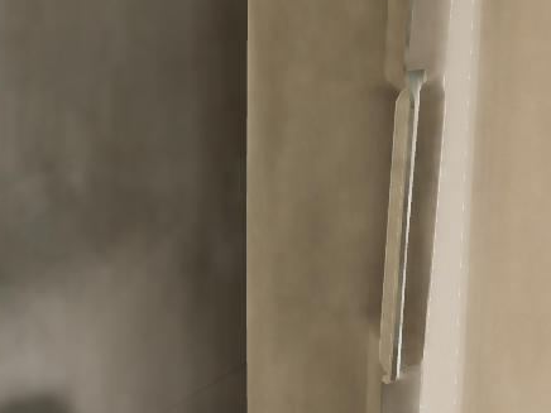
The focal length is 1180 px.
- What is the Euclidean distance between point <239, 351> and point <521, 286>?
(1) 8 cm
(2) 17 cm
- 1
- Can you tell how far point <484, 297> is from the camera?
(1) 14 cm
(2) 47 cm
(3) 85 cm
(4) 25 cm
- 4
- Find the depth of point <262, 341>.
(1) 26 cm
(2) 15 cm
- 2
- Is point <432, 186> in excess of 8.4 cm from the lens?
(1) Yes
(2) No
- 1
- For point <521, 286> and point <392, 384>, whose distance to the camera is larger?
(1) point <392, 384>
(2) point <521, 286>
- 2
